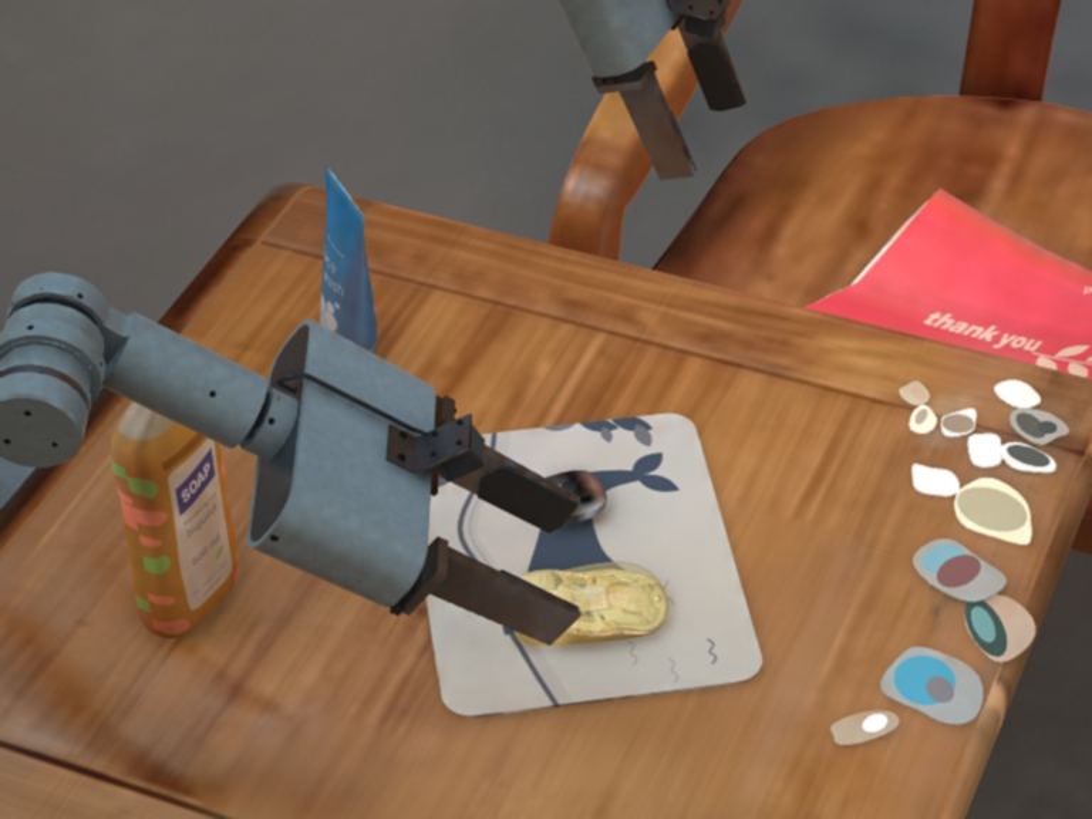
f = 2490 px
Operator: Before I do anything, I need to know how wide the sticker at pixel (1013,515) is. Give it in cm. Roughly is fine.
Robot: 5
Operator: What does the blue sticker at pixel (944,676) measure across? Give it in cm. Roughly is fine.
Robot: 6
